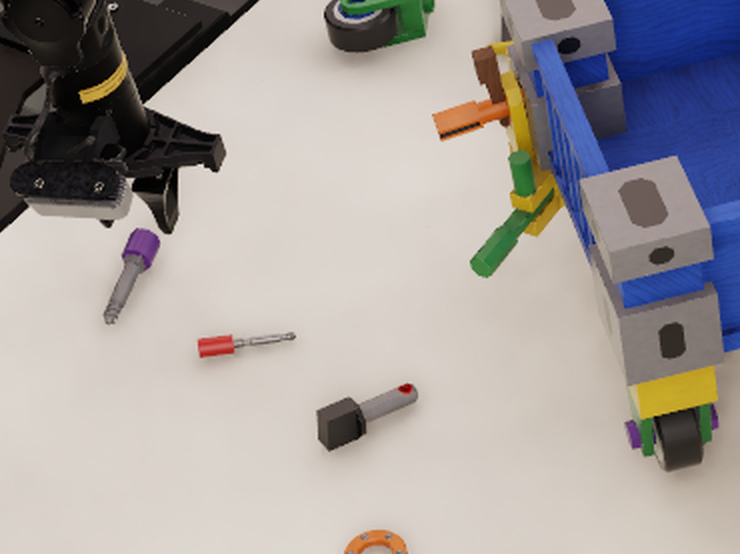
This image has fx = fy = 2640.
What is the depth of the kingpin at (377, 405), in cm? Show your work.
Physical size ≈ 7.2 cm
Endpoints: (318, 433), (415, 389)
Size in the image = √((415 − 318)² + (433 − 389)²) = 107 px
Depth = focal length × physical size ÷ size in the image = 2640 × 7.2 ÷ 107 = 177.6 cm
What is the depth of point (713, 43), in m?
1.769
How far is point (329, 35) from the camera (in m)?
2.074
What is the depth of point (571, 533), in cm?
164.0
